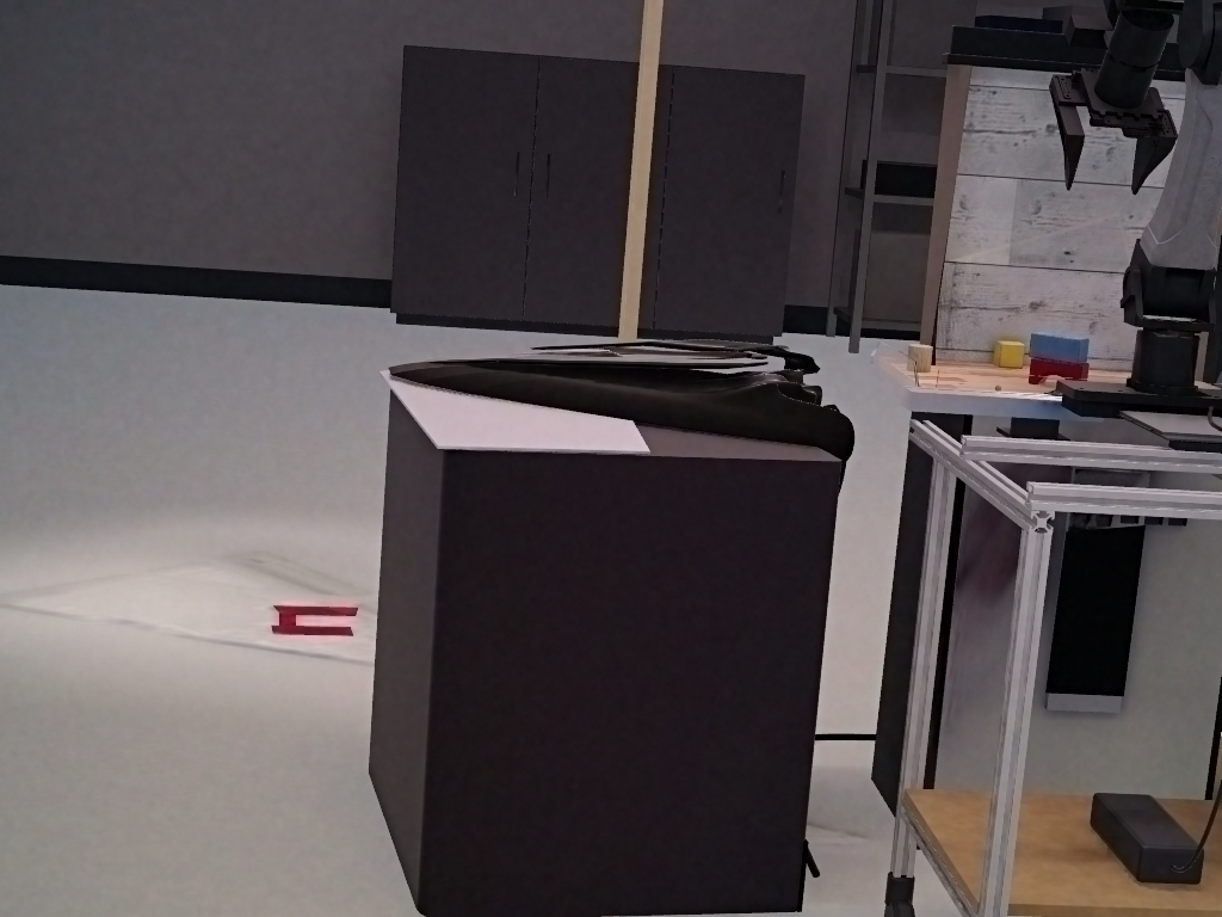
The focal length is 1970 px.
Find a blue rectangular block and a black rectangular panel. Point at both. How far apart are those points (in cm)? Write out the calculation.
Blue rectangular block: at (1045, 342), depth ≈ 224.5 cm
Black rectangular panel: at (1080, 674), depth ≈ 224.2 cm
Offset in the image plane ≈ 37.9 cm
Depth offset = 224.5 − 224.2 = 0.3 cm
Total distance = √(offset in the image plane² + depth offset²) = √(37.9² + 0.3²) = 37.9 cm
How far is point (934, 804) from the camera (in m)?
1.94
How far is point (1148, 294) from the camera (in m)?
1.97
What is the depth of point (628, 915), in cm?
204.0
